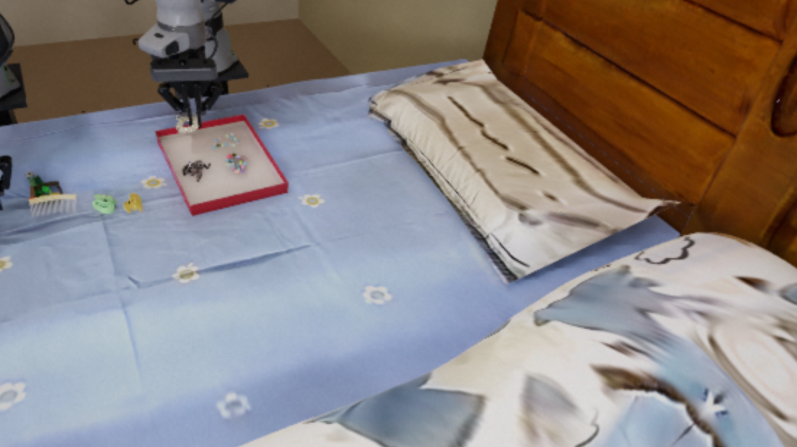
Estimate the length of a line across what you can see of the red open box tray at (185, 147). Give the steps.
Physical size ≈ 22.2 cm
Edge pixels: (171, 174), (268, 150)
Apparent size = √((268 - 171)² + (174 - 150)²) = 100 px
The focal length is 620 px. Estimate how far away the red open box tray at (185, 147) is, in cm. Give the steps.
Distance from the camera = focal length · physical size / apparent size = 620 · 22.2 / 100 = 137.6 cm
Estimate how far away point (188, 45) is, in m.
1.209
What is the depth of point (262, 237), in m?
1.231
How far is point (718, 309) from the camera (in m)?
0.919
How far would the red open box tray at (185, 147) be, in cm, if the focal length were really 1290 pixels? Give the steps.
Distance from the camera = focal length · physical size / apparent size = 1290 · 22.2 / 100 = 286.4 cm
